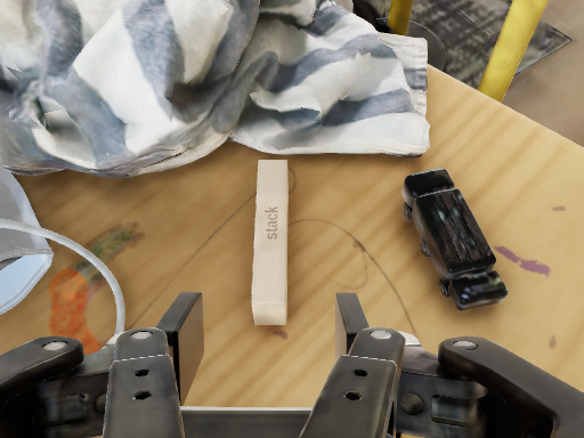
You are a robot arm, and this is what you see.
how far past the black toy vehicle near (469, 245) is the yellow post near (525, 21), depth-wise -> 83.7 cm.
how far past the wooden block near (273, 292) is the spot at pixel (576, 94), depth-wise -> 143.4 cm.
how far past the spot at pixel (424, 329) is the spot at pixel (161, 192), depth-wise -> 4.3 cm.
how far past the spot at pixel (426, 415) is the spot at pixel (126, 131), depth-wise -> 11.9 cm.
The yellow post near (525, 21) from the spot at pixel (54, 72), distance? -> 107.1 cm.
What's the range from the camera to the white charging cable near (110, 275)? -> 24.2 cm.
